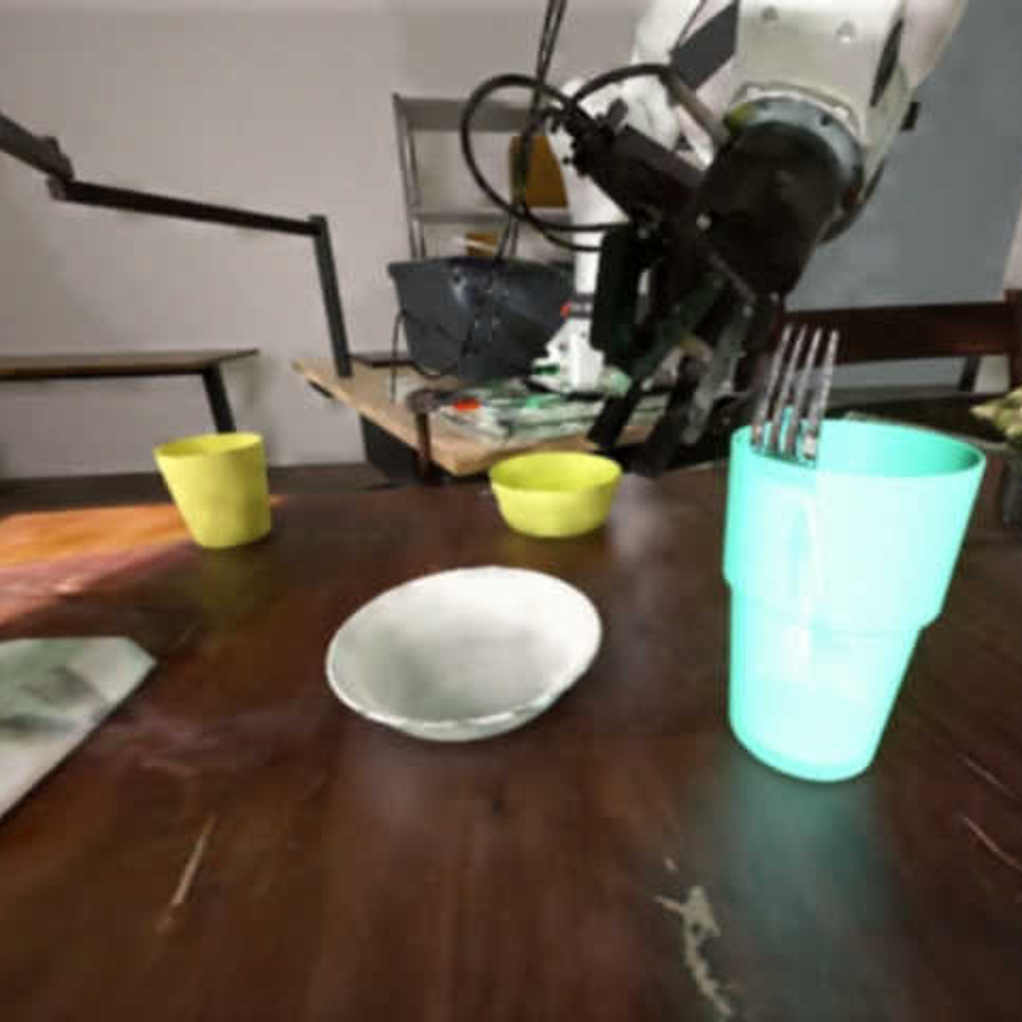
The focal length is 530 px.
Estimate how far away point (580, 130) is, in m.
0.32
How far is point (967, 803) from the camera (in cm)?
21.7
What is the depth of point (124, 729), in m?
0.26
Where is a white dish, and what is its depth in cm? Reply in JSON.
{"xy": [443, 631], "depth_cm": 32.3}
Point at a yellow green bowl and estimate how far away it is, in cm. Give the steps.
Position in the image: (554, 497)
Edge pixels: (496, 493), (613, 493)
Size in pixels = 613 - 496 = 117 px
Actual size ≈ 10.0 cm
Depth = focal length × actual size / size in pixels = 530 × 10.0 / 117 = 45.3 cm
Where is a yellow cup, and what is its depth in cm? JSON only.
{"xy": [224, 512], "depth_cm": 43.6}
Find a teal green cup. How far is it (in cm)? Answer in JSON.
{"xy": [808, 578], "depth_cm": 18.8}
